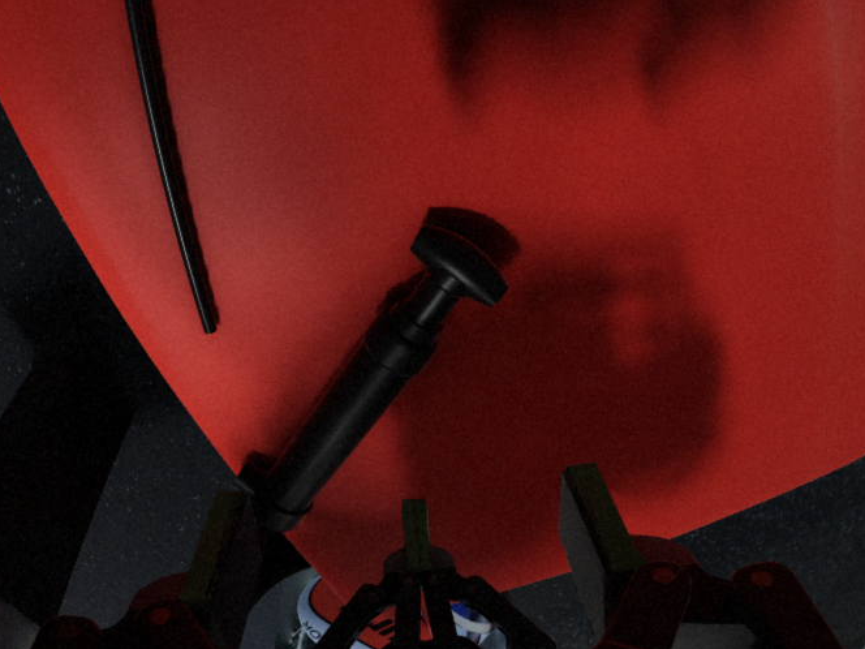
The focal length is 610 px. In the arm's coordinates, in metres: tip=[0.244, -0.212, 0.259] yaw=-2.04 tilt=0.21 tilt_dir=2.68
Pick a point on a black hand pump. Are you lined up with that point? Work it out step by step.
Black hand pump: at (354, 403)
Where the gripper would land: (391, 230)
Gap right in the image ≈ -0.025 m
Gap up in the image ≈ -0.079 m
Image right, in the arm's axes = (cos(yaw), sin(yaw)) = (cos(-2.04), sin(-2.04)) = (-0.452, -0.892)
Image up, in the arm's axes = (-sin(yaw), cos(yaw)) = (0.892, -0.452)
Move = gap right * image right + gap up * image up = -0.025 * (-0.452, -0.892) + (-0.079) * (0.892, -0.452) = (-0.059, 0.058) m
New position = tip + move = (0.244, -0.212) + (-0.059, 0.058) = (0.185, -0.154) m
Distance to move = sqrt((-0.059)^2 + 0.058^2) = 0.083 m
Lined up (within 0.02 m)? 0.083 >= 0.02, so no
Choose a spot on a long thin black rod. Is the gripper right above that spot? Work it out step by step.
Long thin black rod: at (151, 100)
Where the gripper would land: (391, 230)
Gap right in the image ≈ -0.102 m
Gap up in the image ≈ 0.079 m
Image right, in the arm's axes = (cos(yaw), sin(yaw)) = (cos(-2.04), sin(-2.04)) = (-0.452, -0.892)
Image up, in the arm's axes = (-sin(yaw), cos(yaw)) = (0.892, -0.452)
Move = gap right * image right + gap up * image up = -0.102 * (-0.452, -0.892) + 0.079 * (0.892, -0.452) = (0.117, 0.055) m
New position = tip + move = (0.244, -0.212) + (0.117, 0.055) = (0.361, -0.157) m
Distance to move = sqrt(0.117^2 + 0.055^2) = 0.129 m
Lined up (within 0.02 m)? 0.129 >= 0.02, so no
